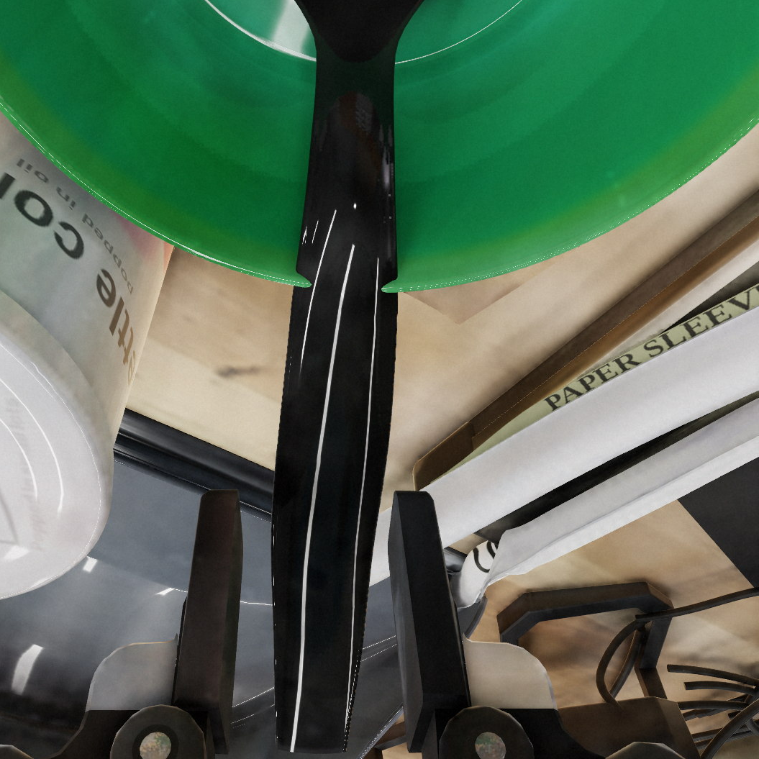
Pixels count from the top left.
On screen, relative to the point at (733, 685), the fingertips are higher.
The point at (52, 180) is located 2.9 inches from the end effector's fingertips.
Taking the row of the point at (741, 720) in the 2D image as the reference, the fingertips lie above it.
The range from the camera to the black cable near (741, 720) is 10.9 inches.
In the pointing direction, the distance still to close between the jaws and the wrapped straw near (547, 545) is 1.3 inches.
